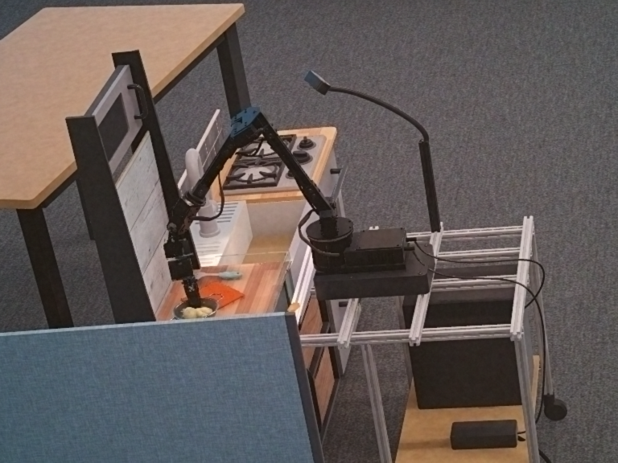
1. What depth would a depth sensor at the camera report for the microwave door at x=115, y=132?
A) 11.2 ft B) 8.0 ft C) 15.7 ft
A
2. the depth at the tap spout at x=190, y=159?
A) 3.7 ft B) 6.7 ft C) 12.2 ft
C
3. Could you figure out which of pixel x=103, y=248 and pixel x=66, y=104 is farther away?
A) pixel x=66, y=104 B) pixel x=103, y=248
A
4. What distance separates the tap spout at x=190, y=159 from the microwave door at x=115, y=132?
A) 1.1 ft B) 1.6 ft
A
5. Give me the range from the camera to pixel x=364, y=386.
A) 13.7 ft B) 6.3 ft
A
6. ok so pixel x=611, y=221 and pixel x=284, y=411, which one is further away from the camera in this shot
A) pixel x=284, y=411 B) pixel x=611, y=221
B
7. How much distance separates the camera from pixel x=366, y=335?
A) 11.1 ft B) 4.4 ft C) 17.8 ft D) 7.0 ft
A
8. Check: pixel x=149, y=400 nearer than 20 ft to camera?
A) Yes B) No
A
